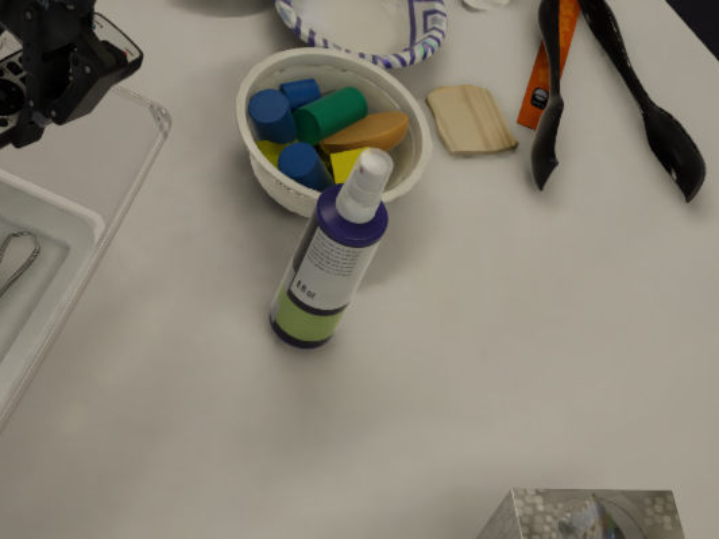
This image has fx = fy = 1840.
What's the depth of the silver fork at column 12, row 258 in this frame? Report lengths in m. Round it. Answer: 1.2 metres.
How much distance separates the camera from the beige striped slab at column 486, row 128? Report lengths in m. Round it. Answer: 1.5 metres.
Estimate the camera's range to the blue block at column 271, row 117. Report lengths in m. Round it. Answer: 1.4 metres.
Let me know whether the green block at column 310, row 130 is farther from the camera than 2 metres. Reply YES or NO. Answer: NO.
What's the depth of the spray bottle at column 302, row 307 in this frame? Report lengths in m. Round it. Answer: 1.3 metres.
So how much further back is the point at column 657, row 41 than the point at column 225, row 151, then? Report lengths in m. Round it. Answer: 0.2 metres.
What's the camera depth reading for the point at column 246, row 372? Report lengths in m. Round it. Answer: 1.3 metres.
